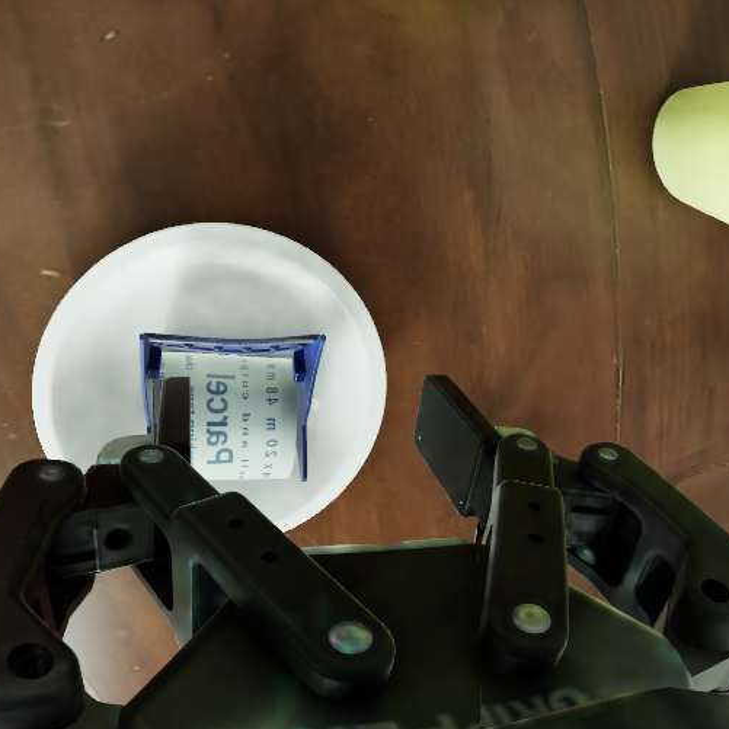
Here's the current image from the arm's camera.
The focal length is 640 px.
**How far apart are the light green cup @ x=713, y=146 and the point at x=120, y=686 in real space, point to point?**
My estimate is 40.7 cm.

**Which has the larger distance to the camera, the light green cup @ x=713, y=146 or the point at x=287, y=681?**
The light green cup @ x=713, y=146 is further away.

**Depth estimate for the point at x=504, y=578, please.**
It's 8.7 cm away.

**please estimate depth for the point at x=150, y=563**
The camera is 11.7 cm from the point at x=150, y=563.

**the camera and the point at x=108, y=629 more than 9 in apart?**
yes

